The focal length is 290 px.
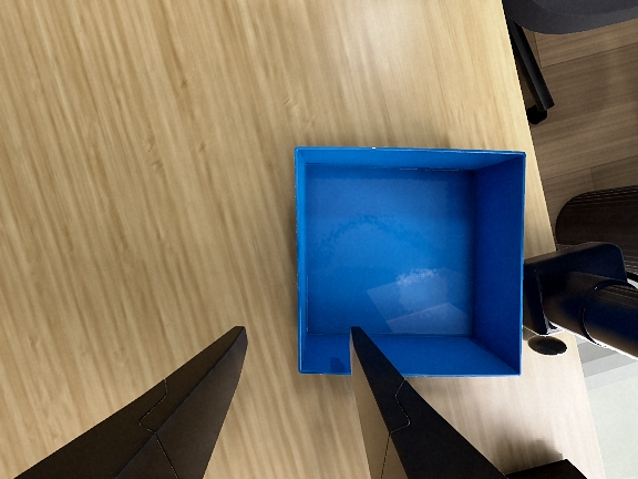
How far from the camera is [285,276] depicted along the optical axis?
0.184m

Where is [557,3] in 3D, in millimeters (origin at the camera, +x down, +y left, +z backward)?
(-384, -392, -462)

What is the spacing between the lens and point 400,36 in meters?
0.175

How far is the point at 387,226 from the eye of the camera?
17.8cm

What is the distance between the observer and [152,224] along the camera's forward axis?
0.184 m

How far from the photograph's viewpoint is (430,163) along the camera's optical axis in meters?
0.161

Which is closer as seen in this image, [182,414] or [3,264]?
[182,414]

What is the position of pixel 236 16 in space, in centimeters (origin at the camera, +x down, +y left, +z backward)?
(-13.3, 4.8, -17.6)

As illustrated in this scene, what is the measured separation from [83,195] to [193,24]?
12.2 cm

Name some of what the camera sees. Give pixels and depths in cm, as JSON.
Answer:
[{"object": "blue bin", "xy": [451, 293], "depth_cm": 18.0}]

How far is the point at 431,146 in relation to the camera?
178 millimetres

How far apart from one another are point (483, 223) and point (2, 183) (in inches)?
11.37

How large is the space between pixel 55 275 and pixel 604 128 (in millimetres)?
1326

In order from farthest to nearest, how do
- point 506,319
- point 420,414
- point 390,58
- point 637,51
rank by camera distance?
point 637,51 > point 390,58 > point 506,319 > point 420,414

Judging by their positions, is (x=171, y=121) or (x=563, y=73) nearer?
(x=171, y=121)

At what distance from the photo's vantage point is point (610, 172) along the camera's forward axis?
35.12 inches

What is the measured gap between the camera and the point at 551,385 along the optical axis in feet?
0.604

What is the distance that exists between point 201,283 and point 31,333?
110 mm
